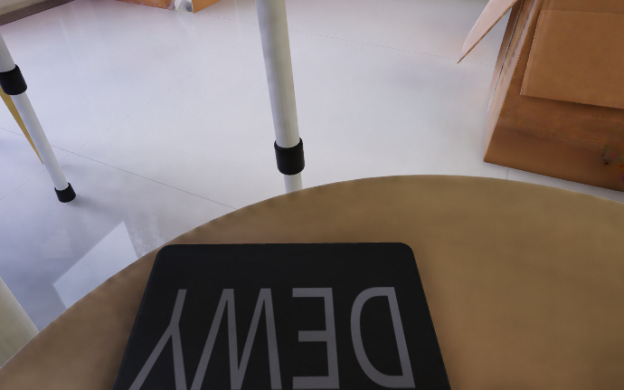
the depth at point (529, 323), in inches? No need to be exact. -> Around 5 inches
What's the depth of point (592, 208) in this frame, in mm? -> Around 167 millimeters
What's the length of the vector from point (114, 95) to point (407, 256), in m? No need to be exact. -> Around 1.09 meters
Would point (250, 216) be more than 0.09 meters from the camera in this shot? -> Yes
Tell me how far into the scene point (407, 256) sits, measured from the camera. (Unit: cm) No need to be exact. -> Around 12 centimeters
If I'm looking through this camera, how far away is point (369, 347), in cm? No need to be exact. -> Around 10 centimeters
